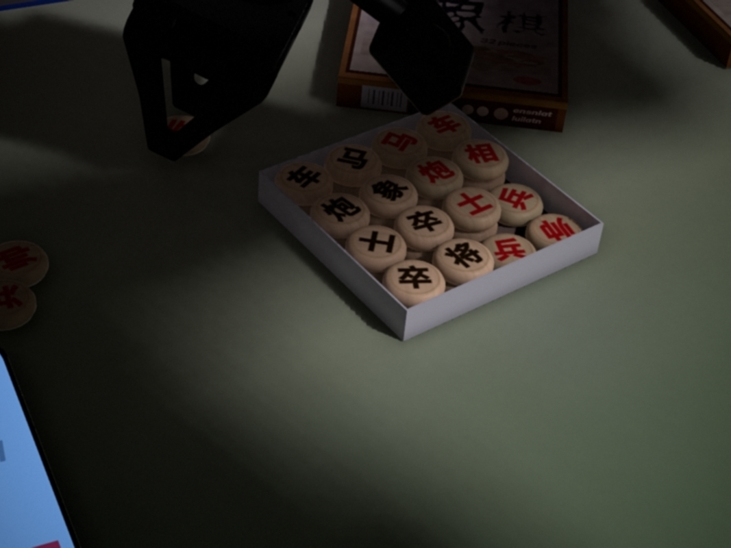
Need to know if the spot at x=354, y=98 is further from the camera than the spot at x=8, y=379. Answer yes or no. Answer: Yes
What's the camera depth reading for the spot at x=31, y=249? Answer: 648 mm
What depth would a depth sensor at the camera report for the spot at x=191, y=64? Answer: 645 mm
